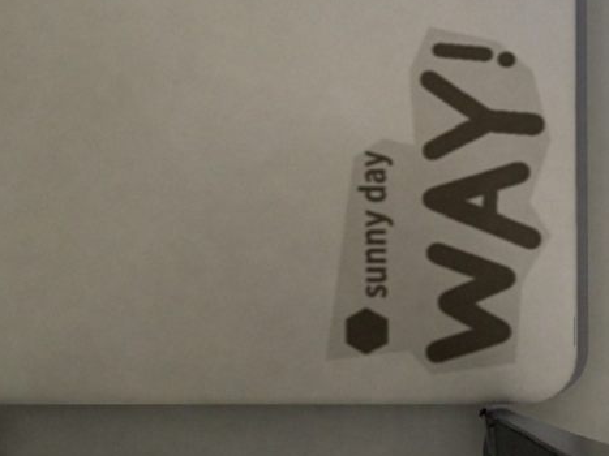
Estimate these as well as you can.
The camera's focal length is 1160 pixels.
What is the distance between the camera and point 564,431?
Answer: Roughly 7.5 in.
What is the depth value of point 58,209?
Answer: Roughly 8.4 in.
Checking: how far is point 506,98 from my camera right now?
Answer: Roughly 8.5 in.
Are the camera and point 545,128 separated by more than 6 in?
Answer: Yes.
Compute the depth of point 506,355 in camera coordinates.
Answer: Roughly 8.4 in.
